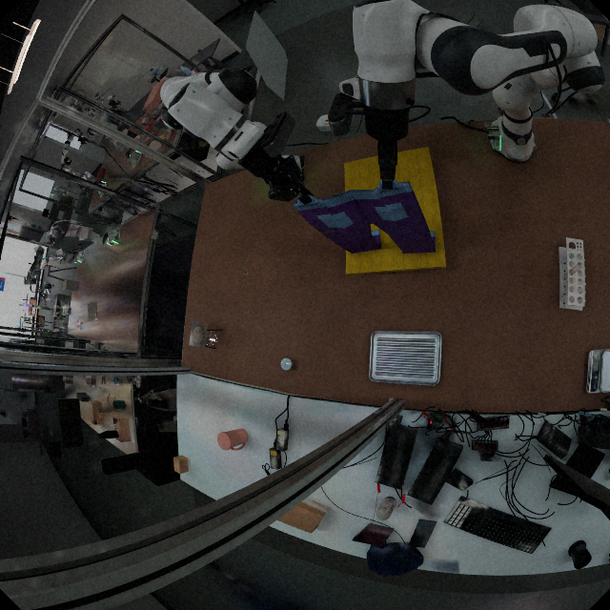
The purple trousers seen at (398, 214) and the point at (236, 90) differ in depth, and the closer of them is the point at (236, 90).
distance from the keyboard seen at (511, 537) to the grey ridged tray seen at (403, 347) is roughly 88.6 centimeters
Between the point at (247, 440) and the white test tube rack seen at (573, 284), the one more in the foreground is the white test tube rack seen at (573, 284).
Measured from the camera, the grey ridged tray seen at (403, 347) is 96.3 centimeters away.
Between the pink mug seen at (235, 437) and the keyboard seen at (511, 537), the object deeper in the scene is the pink mug.
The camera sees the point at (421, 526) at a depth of 79.4 centimeters.
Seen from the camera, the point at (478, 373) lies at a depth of 82.0 centimeters.
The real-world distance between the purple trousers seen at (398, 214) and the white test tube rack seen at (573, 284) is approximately 63.1 centimeters.
